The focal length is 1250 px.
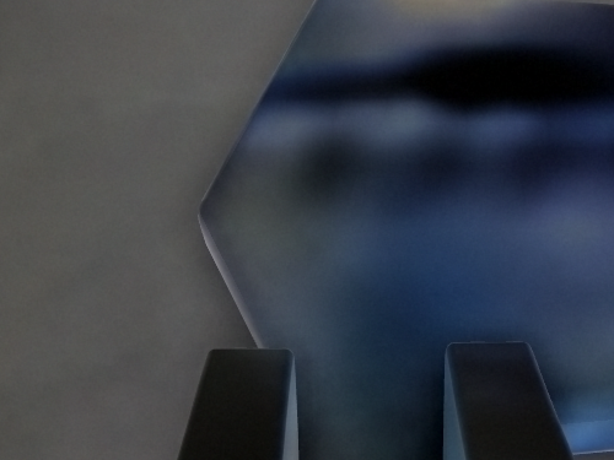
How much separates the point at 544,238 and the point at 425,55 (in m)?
0.027

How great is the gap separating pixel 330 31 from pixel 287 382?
5.5 cm

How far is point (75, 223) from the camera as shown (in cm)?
16.0

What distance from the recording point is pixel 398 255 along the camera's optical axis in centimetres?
12.1

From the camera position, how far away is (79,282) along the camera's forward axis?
0.155m

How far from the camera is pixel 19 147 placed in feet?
0.555

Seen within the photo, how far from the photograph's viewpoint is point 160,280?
154 millimetres

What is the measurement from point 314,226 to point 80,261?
0.144ft

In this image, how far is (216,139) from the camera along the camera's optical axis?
0.166 metres

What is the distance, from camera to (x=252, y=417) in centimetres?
9.0

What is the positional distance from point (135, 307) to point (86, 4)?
0.180 feet

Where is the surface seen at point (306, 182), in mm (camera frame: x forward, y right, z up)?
(128, 0, 5)

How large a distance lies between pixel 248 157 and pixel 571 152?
0.033m

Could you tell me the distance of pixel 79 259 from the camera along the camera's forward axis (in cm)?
15.7

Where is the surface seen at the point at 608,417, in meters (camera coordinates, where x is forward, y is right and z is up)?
(0.110, 0.026, -0.017)

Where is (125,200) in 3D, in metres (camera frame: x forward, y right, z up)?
(0.162, -0.023, 0.004)

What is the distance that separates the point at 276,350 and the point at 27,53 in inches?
3.62

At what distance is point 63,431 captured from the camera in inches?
5.63
